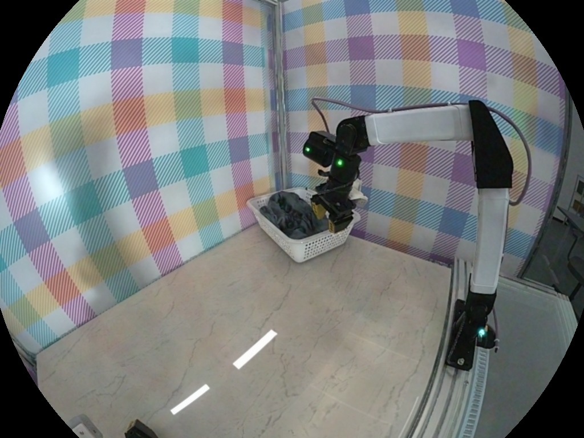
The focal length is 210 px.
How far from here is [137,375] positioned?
10.35 inches

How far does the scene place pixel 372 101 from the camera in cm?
56.0

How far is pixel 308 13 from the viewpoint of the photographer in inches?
20.17

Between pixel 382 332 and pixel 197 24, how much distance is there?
95.4 centimetres

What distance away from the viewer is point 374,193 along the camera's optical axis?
0.689 m

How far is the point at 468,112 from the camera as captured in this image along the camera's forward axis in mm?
195

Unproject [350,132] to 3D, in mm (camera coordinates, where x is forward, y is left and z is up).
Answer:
(332, -101, 150)

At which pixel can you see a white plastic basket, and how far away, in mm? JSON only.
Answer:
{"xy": [298, 247], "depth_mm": 544}

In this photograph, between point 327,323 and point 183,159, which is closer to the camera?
point 327,323

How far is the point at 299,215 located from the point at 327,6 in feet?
2.600

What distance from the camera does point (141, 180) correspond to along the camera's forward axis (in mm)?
452

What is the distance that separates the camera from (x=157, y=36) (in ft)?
1.074

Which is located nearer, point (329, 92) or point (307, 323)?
point (307, 323)

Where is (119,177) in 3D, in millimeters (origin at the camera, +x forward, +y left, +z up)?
(400, 437, 106)

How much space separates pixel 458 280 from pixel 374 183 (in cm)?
42.8

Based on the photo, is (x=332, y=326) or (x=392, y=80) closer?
(x=332, y=326)

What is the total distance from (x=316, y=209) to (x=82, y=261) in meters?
0.647

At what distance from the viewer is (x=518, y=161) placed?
326mm
